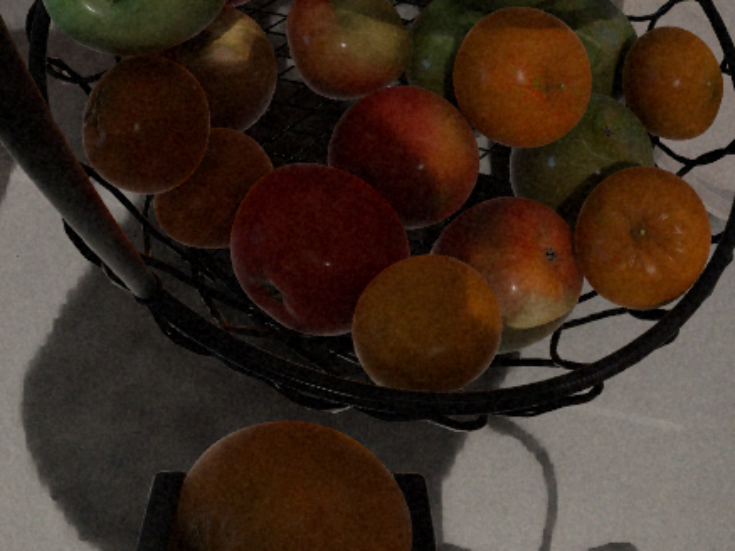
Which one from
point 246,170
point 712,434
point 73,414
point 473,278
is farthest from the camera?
point 712,434

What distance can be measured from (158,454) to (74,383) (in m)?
0.06

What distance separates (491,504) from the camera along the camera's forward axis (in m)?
0.24

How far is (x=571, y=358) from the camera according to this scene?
0.870ft

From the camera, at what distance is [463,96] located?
189 millimetres

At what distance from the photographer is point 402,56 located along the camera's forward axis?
22.3cm

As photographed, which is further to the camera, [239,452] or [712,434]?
[712,434]

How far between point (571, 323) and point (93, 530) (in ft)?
0.81

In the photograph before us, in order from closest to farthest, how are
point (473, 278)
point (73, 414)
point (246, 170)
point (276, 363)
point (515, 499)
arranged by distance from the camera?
point (276, 363), point (473, 278), point (246, 170), point (73, 414), point (515, 499)

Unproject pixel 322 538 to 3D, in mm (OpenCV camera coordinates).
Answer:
(-7, 42, 76)

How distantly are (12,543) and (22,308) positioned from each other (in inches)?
5.04

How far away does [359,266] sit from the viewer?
176 millimetres

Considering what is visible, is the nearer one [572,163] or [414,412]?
[414,412]

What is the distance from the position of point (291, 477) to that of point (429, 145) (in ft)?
0.46

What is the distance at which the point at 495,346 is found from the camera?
161 millimetres

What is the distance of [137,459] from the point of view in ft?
0.74

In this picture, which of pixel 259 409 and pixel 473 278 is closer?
pixel 473 278

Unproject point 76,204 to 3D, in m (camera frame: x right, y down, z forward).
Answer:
(-0.043, -0.011, 0.069)

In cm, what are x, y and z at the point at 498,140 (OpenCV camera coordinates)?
(5.1, -5.2, 19.5)

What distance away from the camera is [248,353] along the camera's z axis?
0.458ft

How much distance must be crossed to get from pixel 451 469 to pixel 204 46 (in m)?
0.23

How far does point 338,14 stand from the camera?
208 millimetres

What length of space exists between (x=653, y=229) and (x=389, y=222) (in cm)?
9.4
